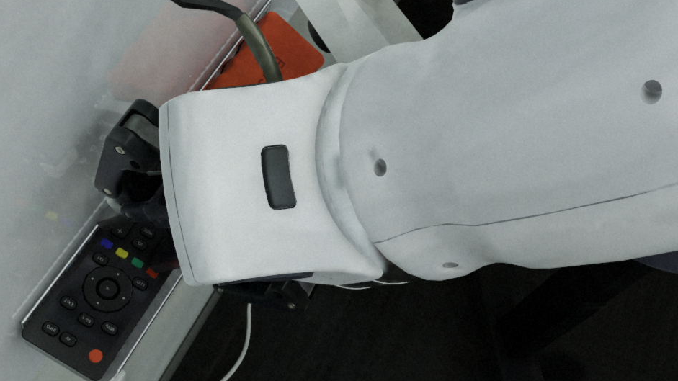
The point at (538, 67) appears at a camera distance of 7.9 inches.
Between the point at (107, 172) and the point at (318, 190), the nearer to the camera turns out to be the point at (318, 190).
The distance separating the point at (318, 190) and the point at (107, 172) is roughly 6.0 inches.
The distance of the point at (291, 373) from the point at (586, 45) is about 51.4 inches.
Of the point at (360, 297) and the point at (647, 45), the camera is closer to the point at (647, 45).
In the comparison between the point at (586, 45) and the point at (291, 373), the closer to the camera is the point at (586, 45).
